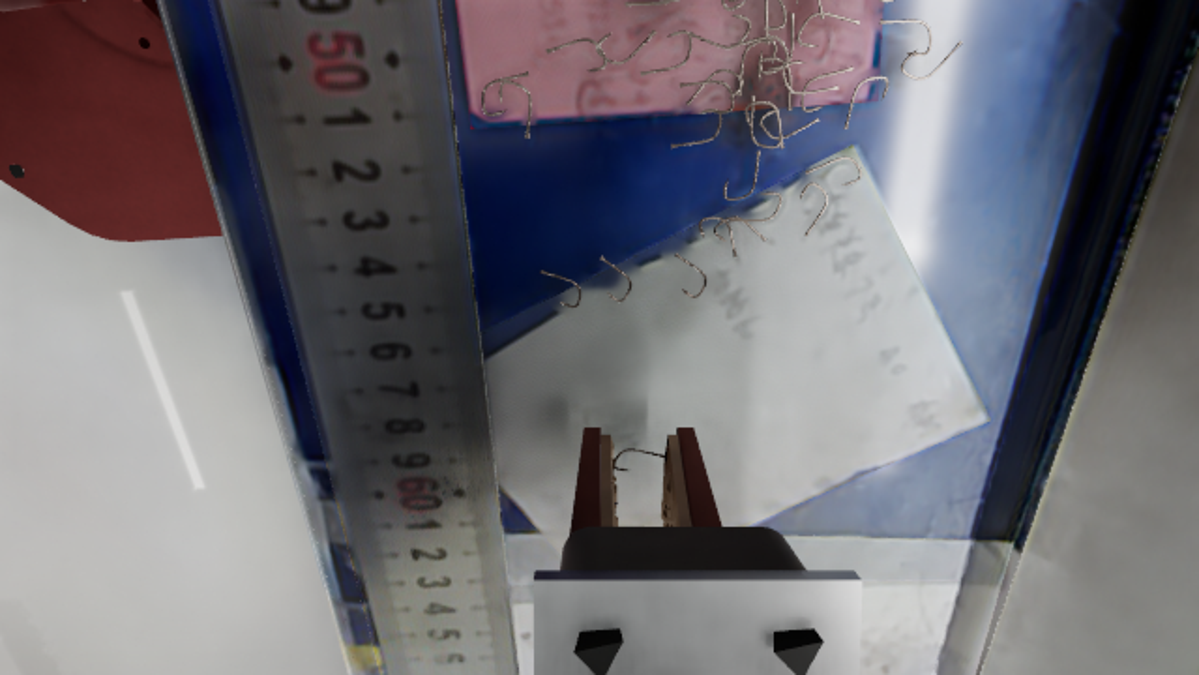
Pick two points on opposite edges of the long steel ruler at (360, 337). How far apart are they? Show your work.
Physical size: about 4.1 cm
Opposite edges: (296, 345), (479, 323)
Apparent size = sqrt((479 - 296)^2 + (345 - 323)^2) = 184 px
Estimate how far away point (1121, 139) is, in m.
0.143
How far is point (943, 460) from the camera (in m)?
0.180
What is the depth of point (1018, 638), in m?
0.187
